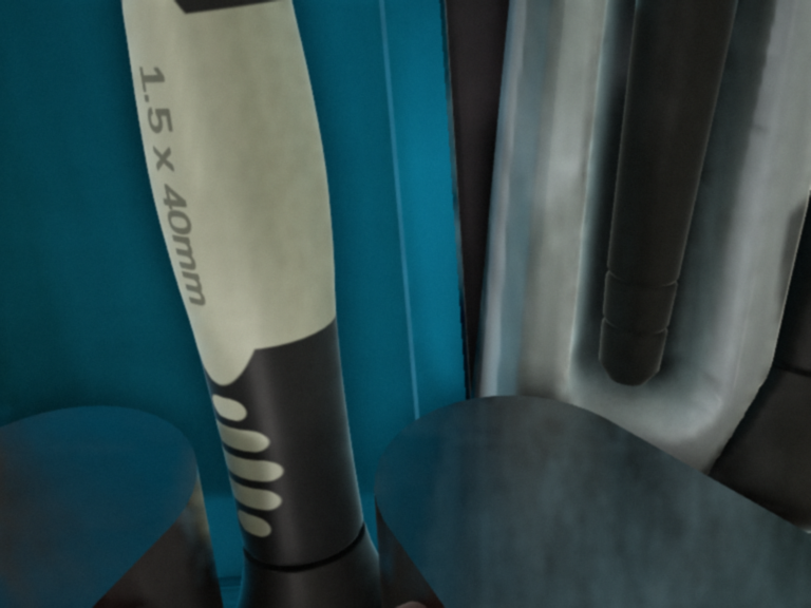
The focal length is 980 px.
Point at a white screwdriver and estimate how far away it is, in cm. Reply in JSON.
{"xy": [195, 87], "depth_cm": 6.9}
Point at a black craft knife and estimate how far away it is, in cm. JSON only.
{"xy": [665, 107], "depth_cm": 8.3}
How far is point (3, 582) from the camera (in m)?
0.06
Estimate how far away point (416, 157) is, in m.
0.10
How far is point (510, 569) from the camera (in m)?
0.06
